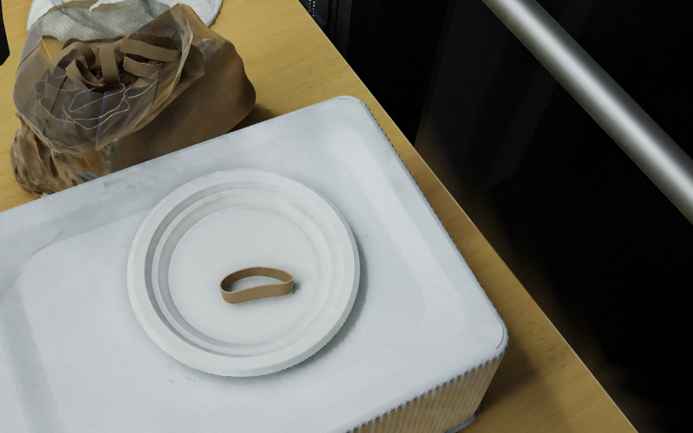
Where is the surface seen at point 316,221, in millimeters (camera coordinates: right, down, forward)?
(-24, 4, 606)

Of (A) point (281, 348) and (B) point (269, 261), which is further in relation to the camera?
(B) point (269, 261)

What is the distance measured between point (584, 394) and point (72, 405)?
0.456 meters

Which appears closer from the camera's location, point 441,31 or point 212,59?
point 212,59

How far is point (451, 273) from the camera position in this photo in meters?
0.595

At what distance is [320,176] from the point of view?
64.0 cm

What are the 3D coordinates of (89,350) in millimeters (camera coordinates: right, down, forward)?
(-184, 96, 551)

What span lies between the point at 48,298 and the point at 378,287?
246 millimetres

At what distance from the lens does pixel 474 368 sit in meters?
0.561

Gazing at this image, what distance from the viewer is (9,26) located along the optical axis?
90.6cm

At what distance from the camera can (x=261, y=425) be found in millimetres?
528

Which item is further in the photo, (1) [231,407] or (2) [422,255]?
(2) [422,255]

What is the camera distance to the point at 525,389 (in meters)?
0.720

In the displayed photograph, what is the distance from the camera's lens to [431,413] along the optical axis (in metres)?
0.603

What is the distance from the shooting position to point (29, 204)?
603 mm

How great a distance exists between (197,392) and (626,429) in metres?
0.404

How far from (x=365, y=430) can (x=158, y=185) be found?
0.831ft
